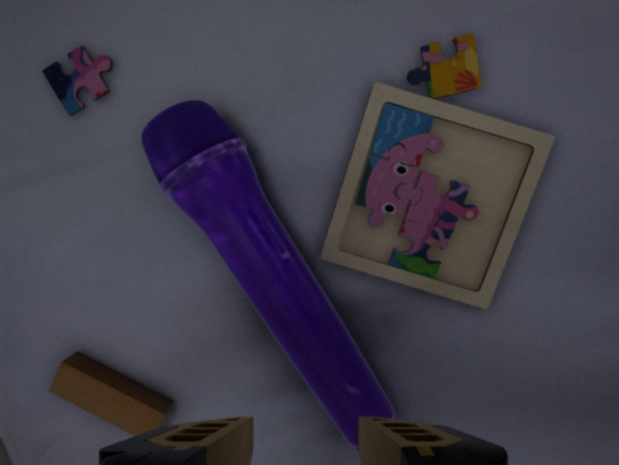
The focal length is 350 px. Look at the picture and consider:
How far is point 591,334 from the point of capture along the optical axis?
0.717 feet

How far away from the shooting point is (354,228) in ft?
0.699

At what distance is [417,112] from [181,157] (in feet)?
0.434

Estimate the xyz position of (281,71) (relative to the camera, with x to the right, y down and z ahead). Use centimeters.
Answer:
(-1.7, -9.6, 20.6)

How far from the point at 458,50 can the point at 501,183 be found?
0.081 meters

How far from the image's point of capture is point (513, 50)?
198 millimetres

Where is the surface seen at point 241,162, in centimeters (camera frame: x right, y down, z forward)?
(-3.5, -3.6, 17.8)

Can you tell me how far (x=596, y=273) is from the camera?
213 millimetres

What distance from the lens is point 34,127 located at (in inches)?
8.54

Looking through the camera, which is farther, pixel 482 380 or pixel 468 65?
pixel 482 380

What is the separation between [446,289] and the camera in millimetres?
213

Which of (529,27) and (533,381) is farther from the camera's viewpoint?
(533,381)

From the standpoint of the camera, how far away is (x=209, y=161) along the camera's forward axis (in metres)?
0.167

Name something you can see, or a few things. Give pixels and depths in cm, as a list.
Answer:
- purple toy microphone (239, 221): 17.5 cm
- jellyfish puzzle board (483, 161): 20.4 cm

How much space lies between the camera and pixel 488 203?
0.207 meters

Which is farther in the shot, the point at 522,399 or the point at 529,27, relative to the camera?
the point at 522,399

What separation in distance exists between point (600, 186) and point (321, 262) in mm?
173

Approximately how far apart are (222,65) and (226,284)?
0.441 feet
